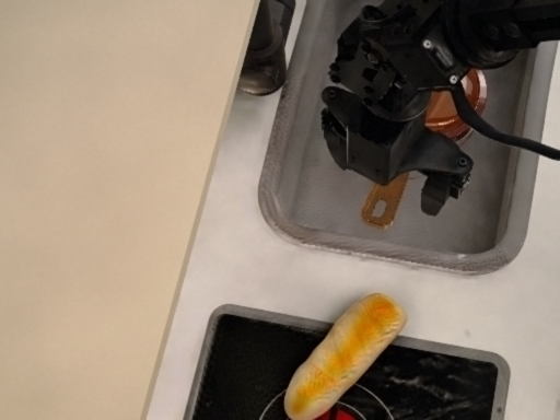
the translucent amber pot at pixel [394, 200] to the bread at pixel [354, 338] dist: 6in
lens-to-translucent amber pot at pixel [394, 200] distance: 37in
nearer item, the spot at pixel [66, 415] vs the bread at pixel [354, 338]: The spot at pixel [66, 415]
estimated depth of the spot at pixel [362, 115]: 30in
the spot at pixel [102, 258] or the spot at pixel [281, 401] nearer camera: The spot at pixel [102, 258]
